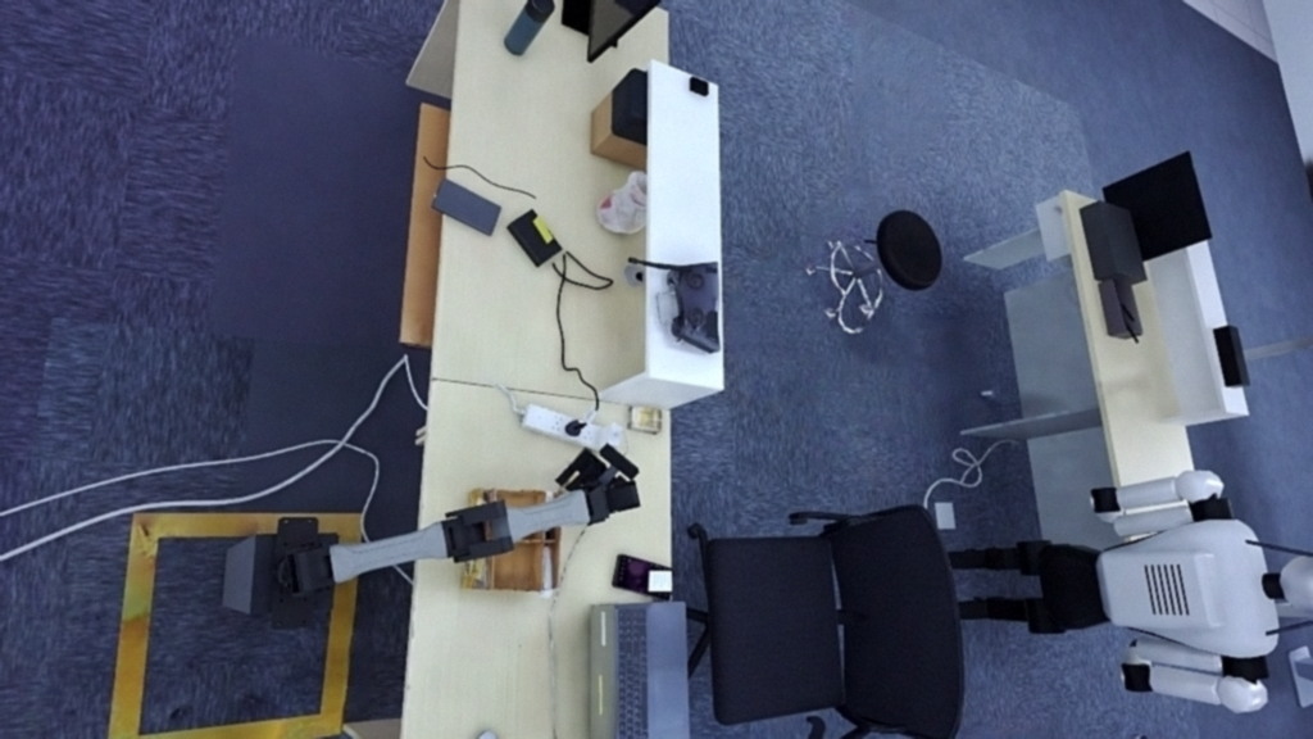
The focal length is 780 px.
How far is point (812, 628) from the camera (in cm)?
241.3
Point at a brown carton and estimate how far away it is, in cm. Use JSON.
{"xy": [604, 144], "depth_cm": 199.9}
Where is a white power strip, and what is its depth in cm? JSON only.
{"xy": [543, 421], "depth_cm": 177.2}
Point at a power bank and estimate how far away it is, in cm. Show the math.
Pixel: (478, 207)
Edge pixels: (437, 192), (496, 221)
Apparent span = √((496 − 437)² + (221 − 192)²) = 66 px
Actual span ≈ 14.6 cm
Depth = focal length × actual span / apparent span = 780 × 14.6 / 66 = 172.5 cm
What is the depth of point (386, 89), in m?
2.58
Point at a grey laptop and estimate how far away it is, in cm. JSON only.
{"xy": [652, 701], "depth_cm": 176.8}
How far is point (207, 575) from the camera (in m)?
2.01
